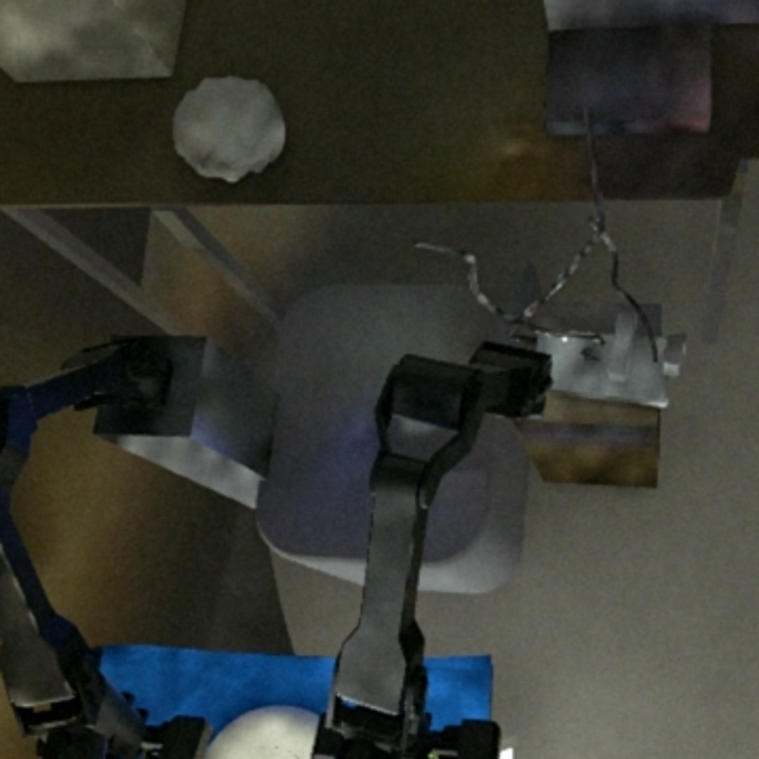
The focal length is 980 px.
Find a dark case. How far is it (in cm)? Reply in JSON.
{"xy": [604, 62], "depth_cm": 134.8}
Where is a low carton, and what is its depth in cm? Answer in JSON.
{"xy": [604, 435], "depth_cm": 153.0}
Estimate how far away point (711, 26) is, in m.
1.338
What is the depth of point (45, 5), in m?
1.364
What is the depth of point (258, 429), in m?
1.488
